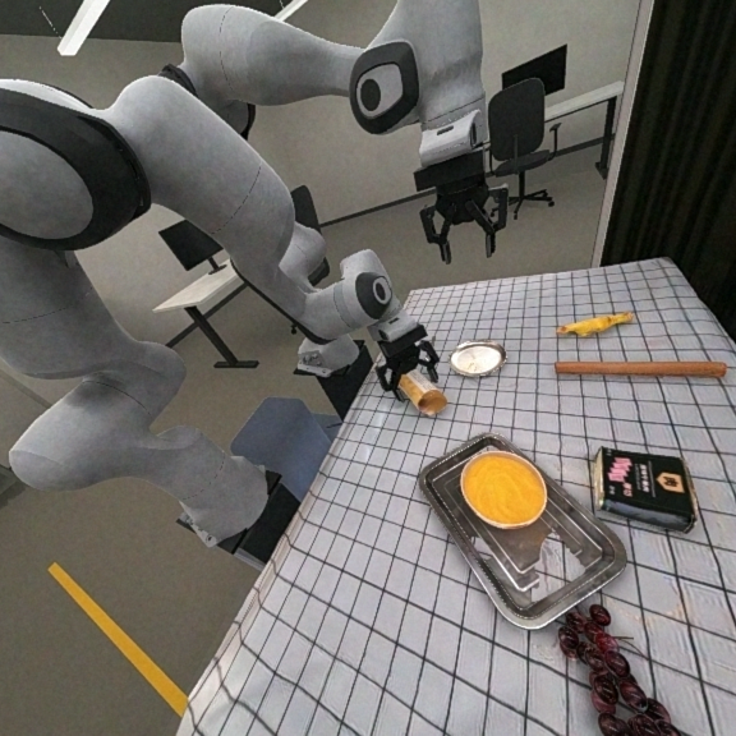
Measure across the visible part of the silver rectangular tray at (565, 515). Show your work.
Actual span ≈ 18.6 cm
Edges: (465, 560), (566, 490)
Apparent span = √((566 − 465)² + (560 − 490)²) = 123 px
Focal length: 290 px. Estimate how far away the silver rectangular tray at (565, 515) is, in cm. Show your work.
Distance from the camera = focal length × actual span / apparent span = 290 × 18.6 / 123 = 43.9 cm
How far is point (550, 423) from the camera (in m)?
0.544
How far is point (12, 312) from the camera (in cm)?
28.0
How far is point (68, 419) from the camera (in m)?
0.370
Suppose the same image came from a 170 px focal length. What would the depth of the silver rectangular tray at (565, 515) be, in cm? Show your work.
Distance from the camera = focal length × actual span / apparent span = 170 × 18.6 / 123 = 25.7 cm
